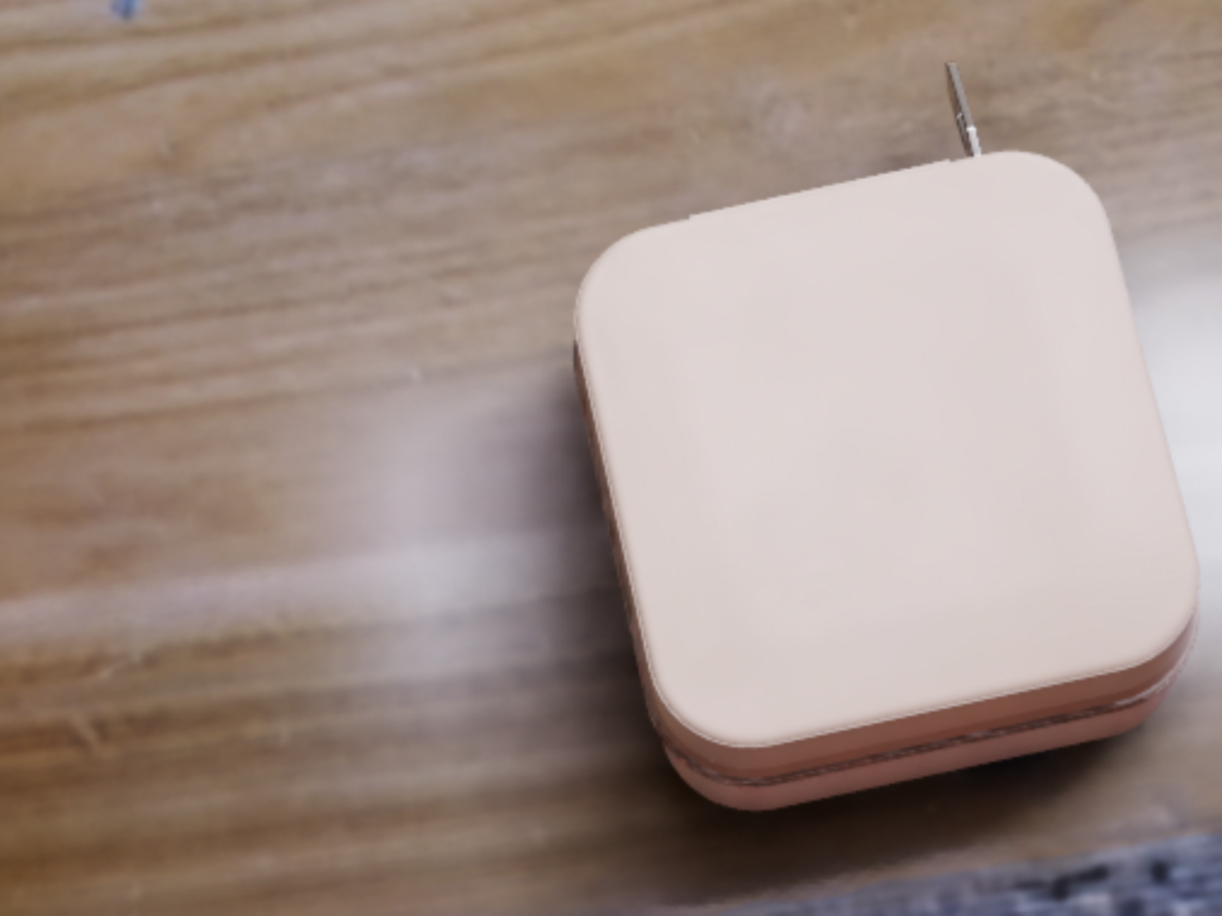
Prompt: width of the pink jewelry box near (953, 495)? In centimetres, please.
Response: 9.8 cm

